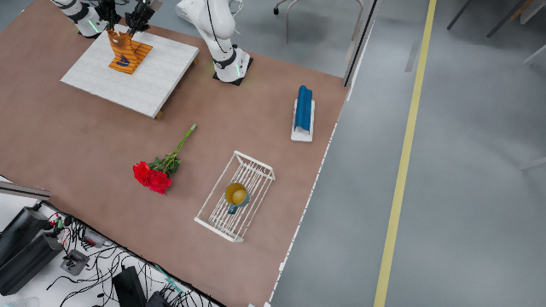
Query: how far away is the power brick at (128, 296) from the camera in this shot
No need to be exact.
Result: Around 89 cm
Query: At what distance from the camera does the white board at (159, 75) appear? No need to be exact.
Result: Around 121 cm
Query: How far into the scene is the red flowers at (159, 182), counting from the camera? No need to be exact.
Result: Around 95 cm
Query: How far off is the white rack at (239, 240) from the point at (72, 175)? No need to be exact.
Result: Around 95 cm
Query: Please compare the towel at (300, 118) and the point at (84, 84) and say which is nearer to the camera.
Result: The towel at (300, 118)
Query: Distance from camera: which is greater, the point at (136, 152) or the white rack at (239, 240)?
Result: The point at (136, 152)
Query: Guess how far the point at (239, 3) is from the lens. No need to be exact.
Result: Around 253 cm
